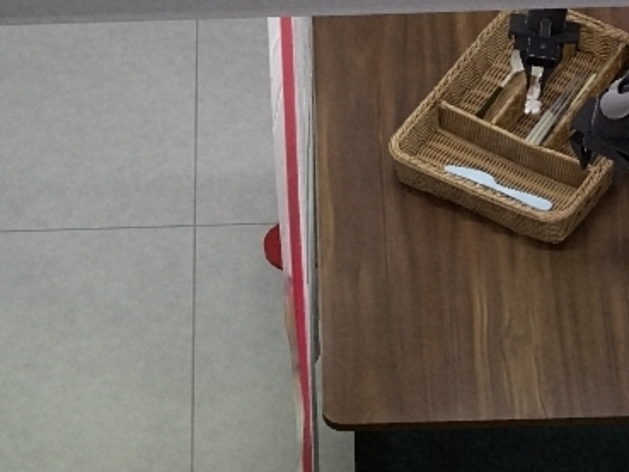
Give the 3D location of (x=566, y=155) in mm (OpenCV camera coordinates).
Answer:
(363, -115, 4406)

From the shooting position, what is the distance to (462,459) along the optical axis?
505.6 centimetres

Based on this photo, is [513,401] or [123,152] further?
[123,152]

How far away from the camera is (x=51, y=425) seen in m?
5.13

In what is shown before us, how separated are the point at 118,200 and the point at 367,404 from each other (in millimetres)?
1418

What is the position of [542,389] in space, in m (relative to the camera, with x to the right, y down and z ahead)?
(0.312, 0.210, 4.187)

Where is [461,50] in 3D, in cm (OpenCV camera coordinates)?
(22.3, -28.3, 466.1)

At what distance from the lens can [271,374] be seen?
520.0 cm

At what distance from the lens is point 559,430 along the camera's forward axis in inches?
200.55

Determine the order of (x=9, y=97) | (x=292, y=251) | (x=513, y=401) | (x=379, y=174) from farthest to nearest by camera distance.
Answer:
(x=9, y=97) → (x=379, y=174) → (x=513, y=401) → (x=292, y=251)

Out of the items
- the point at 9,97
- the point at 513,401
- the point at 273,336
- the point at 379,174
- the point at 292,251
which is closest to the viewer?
the point at 292,251

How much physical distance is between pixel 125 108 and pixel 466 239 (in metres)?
1.42

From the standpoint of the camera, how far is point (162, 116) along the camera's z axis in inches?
222.14

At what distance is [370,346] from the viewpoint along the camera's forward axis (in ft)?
13.94

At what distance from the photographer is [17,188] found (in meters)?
5.52

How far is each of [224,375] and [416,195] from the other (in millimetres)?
862

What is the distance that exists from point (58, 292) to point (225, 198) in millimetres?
364

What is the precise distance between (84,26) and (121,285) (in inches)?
26.92

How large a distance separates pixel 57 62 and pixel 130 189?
37.5 centimetres

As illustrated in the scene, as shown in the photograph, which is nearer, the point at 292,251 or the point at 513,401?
the point at 292,251

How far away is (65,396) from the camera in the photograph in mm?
5176

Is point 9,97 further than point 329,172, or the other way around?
point 9,97

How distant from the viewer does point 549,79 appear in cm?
458.7
